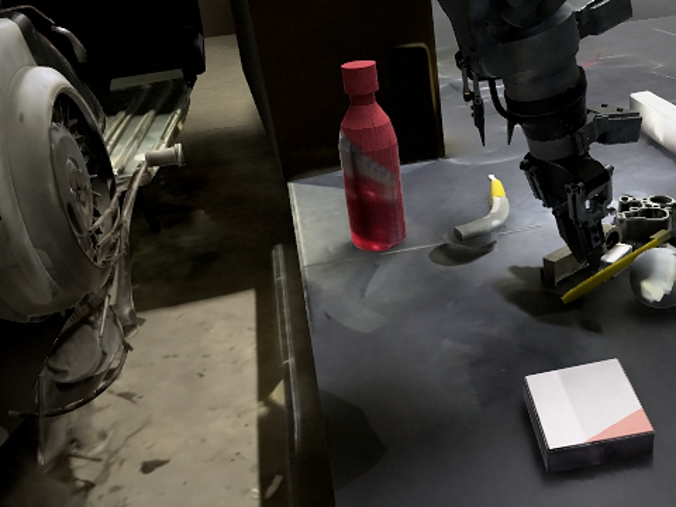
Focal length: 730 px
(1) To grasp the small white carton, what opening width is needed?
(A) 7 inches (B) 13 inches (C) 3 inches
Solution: C
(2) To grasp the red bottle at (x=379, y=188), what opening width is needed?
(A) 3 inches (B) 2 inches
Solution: A
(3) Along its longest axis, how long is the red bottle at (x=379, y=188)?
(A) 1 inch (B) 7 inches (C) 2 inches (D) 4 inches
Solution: B
